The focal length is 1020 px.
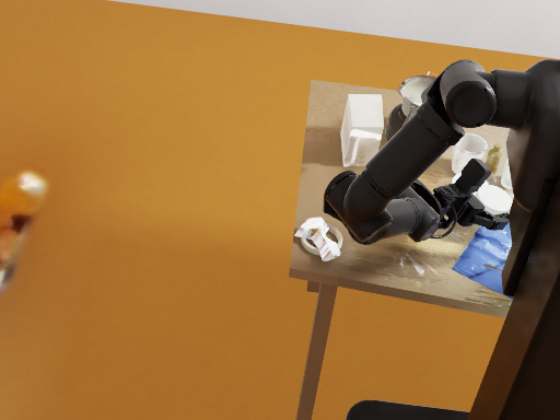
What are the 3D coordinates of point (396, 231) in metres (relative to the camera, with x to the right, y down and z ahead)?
(0.232, 0.042, 2.040)

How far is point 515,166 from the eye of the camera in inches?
69.74

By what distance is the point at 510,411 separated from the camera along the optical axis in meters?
1.86

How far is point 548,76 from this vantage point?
1736 mm

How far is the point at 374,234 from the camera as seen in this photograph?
1.91m

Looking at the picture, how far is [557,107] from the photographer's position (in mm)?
1659

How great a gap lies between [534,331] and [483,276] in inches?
24.67

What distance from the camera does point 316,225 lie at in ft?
7.72

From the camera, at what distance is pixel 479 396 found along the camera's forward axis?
6.824ft

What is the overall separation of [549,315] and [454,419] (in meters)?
1.02

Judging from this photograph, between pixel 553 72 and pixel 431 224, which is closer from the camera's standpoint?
pixel 553 72

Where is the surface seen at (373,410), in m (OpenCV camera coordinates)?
(0.240, 0.515, 2.628)

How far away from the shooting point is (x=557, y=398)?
1.82m

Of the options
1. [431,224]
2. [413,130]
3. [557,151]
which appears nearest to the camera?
[557,151]

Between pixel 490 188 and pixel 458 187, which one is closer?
pixel 458 187

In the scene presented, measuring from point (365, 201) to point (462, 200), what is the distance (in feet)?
1.56

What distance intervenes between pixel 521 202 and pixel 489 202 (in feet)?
1.99

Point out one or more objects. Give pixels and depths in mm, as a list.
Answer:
- crumpled tissue [327, 251]: 2312 mm
- white box [363, 108]: 2542 mm
